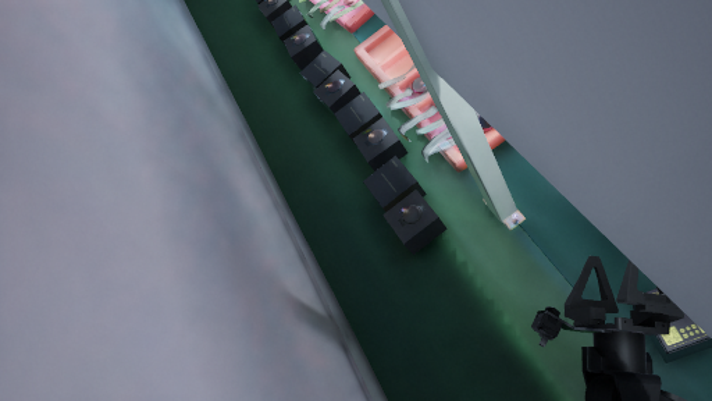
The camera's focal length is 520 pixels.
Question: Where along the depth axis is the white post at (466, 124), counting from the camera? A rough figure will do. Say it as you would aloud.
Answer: Eighty centimetres.

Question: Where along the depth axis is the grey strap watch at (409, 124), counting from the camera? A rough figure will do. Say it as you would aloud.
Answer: One hundred twenty-three centimetres.

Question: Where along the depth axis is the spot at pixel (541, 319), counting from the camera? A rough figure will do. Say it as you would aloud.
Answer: Sixty-two centimetres.

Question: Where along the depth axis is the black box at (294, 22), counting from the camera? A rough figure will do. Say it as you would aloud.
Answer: One hundred fifty-nine centimetres.

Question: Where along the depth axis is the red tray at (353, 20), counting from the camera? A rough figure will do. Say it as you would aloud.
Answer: One hundred fifty-two centimetres.

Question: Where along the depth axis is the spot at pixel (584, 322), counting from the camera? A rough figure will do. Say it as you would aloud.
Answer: Sixty-five centimetres.

